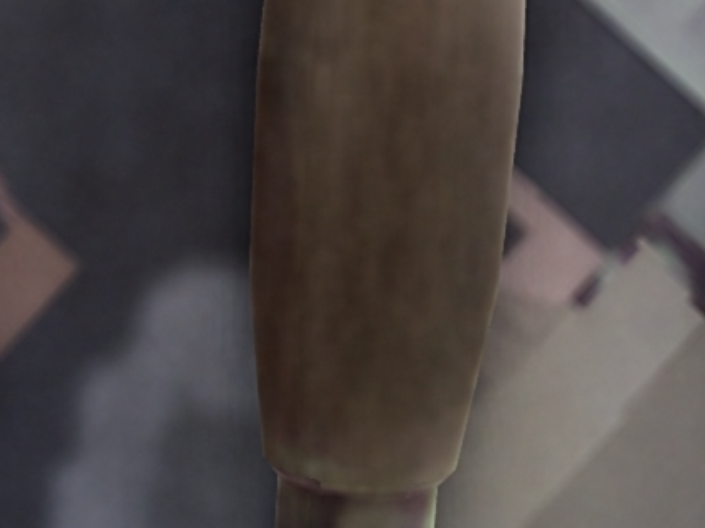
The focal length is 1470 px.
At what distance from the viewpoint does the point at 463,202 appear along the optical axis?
0.13 meters

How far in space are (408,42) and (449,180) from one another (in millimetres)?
13

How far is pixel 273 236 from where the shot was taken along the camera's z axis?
0.450 ft

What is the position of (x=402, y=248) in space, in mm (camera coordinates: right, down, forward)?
(4, -1, 132)

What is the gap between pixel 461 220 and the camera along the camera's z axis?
134 millimetres

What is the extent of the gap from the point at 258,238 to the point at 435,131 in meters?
0.02

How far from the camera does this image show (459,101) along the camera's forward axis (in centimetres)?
13.1

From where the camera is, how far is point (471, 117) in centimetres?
13.2

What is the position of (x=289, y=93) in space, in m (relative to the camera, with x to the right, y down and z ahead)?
(-0.006, -0.016, 0.133)

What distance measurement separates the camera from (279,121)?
0.442 ft

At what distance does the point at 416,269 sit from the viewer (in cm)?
13.3

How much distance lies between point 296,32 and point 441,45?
1.3cm

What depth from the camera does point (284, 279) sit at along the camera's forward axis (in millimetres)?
136

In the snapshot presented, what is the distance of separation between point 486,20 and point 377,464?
0.139 feet

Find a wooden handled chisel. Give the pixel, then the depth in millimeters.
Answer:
[367,398], 136 millimeters
